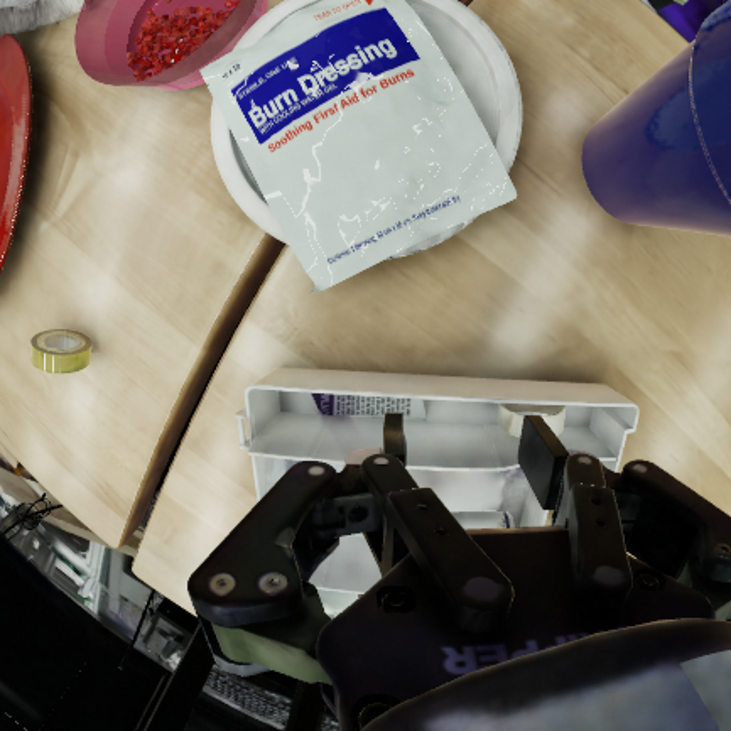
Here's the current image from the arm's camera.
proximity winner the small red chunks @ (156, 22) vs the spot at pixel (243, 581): spot at pixel (243, 581)
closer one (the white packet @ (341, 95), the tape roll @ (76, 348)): white packet
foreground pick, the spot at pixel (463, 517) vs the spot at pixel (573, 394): spot at pixel (573, 394)
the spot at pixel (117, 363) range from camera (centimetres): 26.1
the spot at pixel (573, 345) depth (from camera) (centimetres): 21.8
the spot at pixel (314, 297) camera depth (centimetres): 23.0
